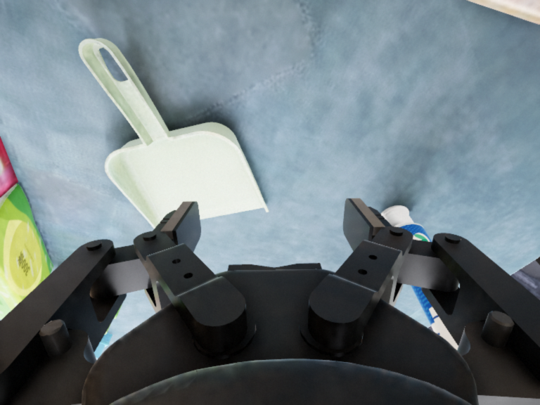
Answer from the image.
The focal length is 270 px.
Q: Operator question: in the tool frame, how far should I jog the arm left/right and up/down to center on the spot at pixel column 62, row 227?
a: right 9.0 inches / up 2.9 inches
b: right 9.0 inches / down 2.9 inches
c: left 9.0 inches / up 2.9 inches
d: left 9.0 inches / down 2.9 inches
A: d: left 9.0 inches / down 2.9 inches
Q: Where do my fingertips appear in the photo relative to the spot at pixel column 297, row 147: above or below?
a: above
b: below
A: b: below
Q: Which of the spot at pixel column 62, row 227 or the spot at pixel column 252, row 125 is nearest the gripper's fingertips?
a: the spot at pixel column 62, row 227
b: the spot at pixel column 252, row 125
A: b: the spot at pixel column 252, row 125
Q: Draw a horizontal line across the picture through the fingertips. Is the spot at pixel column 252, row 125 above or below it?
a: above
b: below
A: a: above
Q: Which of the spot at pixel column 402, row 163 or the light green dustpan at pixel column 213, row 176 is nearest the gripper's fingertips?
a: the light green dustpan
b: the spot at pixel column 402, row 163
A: a: the light green dustpan
